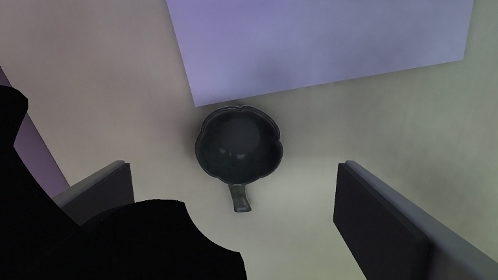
sideways + vertical offset from gripper axis to pixel (168, 47)
No need to be exact. Reply in plain English.

Correction is 5 cm left and 7 cm up.

Quick one: fingertip distance to pixel (449, 40)? No need to be exact. Reply in plain English.

Distance is 18 cm.

How far is pixel (74, 70) displaced sideways from the gripper fingers? No need to be exact. Reply in plain English.

Maybe 12 cm left.

How much farther forward along the gripper's axis is the dark scalloped container at (256, 154) than the fingertips? No need to be exact. Reply in plain English.

Around 10 cm to go.

Work out how far pixel (168, 47) is from the camera's viewpoint. No need to be exact. Reply in plain English.

Maybe 18 cm.

Is the closest approach of the TCP's axis to the dark scalloped container at (256, 154) within 2.9 cm?

Yes.

